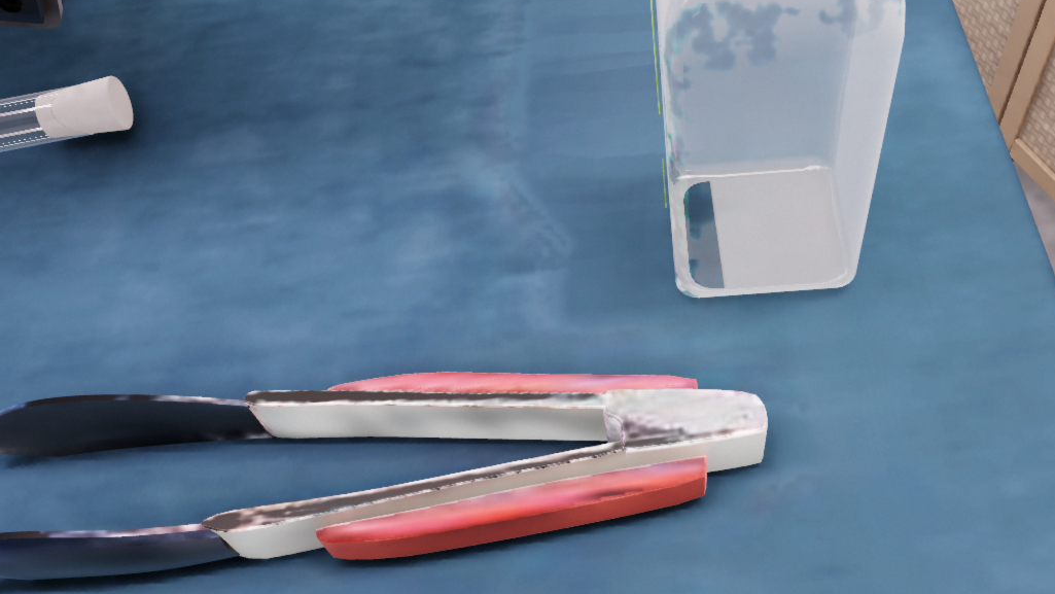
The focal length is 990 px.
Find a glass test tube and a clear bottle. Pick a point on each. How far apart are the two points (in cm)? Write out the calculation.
Glass test tube: pixel (19, 117), depth ~ 35.5 cm
Clear bottle: pixel (743, 31), depth ~ 22.3 cm
Offset across the image ~ 24.5 cm
Depth offset = 35.5 - 22.3 = 13.2 cm
Total distance = sqrt(offset across the image**2 + depth offset**2) = sqrt(24.5**2 + 13.2**2) = 27.8 cm
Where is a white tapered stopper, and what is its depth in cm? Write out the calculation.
Location: (107, 102)
Edges: (87, 82), (95, 132)
Size in the image = sqrt((95 - 87)**2 + (132 - 82)**2) = 51 px
Physical size ~ 1.8 cm
Distance from the camera = focal length * physical size / size in the image = 990 * 1.8 / 51 = 34.9 cm
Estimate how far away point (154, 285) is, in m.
0.33
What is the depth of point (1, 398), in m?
0.31
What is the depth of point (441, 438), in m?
0.29
